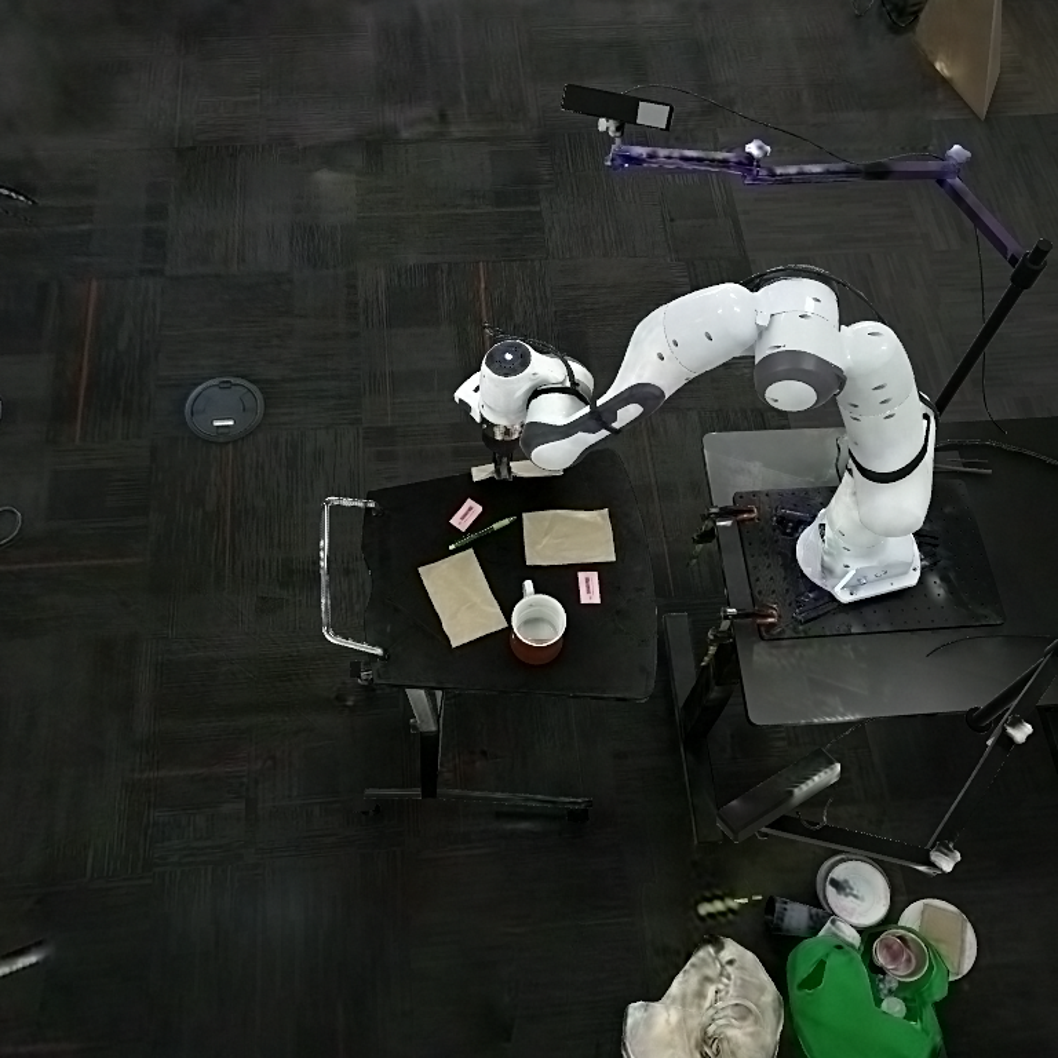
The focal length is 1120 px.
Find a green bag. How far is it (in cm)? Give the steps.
Location: (878, 1027)
Opposite edges: (787, 987), (947, 987)
Span in the image = 947 − 787 = 160 px
Real span ≈ 38.4 cm
Distance from the camera = focal length × real span ÷ span in the image = 1120 × 38.4 ÷ 160 = 268.8 cm
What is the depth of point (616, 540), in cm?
205.9
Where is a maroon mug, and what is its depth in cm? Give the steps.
Location: (526, 613)
Opposite edges: (530, 663), (543, 595)
Span in the image = √((543 − 530)² + (663 − 595)²) = 69 px
Real span ≈ 12.6 cm
Distance from the camera = focal length × real span ÷ span in the image = 1120 × 12.6 ÷ 69 = 204.5 cm
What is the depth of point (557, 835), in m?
2.780
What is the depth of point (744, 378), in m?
3.473
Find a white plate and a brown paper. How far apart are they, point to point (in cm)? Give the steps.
White plate: at (864, 882), depth ≈ 275.2 cm
Brown paper: at (543, 544), depth ≈ 204.5 cm
Offset in the image plane ≈ 116.3 cm
Depth offset = 275.2 − 204.5 = 70.7 cm
Total distance = √(offset in the image plane² + depth offset²) = √(116.3² + 70.7²) = 136.1 cm
